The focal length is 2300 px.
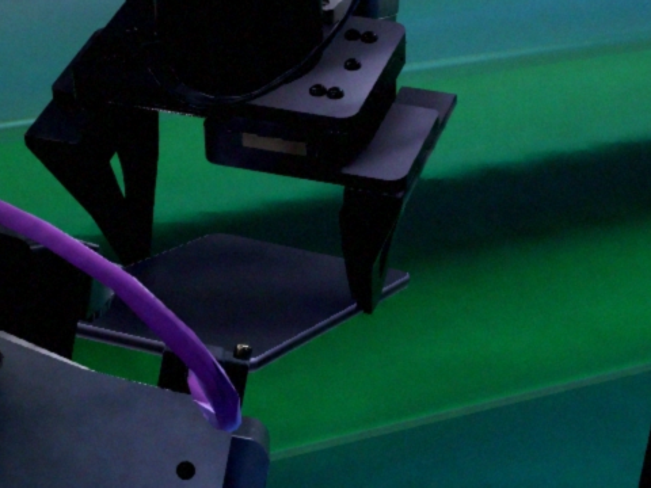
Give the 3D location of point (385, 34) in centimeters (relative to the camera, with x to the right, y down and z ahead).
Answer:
(2.1, -7.3, 79.5)

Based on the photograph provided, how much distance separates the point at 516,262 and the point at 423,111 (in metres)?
0.390

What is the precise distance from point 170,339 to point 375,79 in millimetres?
282

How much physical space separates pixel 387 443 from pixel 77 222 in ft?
0.896

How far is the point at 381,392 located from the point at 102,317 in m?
0.283

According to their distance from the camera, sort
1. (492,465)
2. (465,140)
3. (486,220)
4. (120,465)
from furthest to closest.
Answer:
(465,140) → (486,220) → (492,465) → (120,465)

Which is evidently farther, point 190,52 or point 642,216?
point 642,216

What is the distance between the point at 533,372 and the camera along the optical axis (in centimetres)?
105.6

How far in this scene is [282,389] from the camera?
1022 mm

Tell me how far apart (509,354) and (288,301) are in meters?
0.271

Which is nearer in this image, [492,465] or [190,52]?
[190,52]

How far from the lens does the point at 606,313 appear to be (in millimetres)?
1123

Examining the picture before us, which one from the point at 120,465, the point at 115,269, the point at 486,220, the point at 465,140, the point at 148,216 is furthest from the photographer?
the point at 465,140

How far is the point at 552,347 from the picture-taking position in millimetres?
1082

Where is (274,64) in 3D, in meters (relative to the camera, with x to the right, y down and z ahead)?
(-0.017, -0.060, 0.763)

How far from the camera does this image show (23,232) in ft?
1.653

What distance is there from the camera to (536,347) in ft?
3.546

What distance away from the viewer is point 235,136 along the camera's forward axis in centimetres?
76.7

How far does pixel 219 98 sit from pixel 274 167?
3.5 cm

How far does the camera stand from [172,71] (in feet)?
2.490

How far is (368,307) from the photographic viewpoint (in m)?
0.827

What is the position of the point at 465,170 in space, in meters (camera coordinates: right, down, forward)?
(0.079, -0.042, 1.290)

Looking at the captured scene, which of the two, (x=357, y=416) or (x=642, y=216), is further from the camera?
(x=642, y=216)
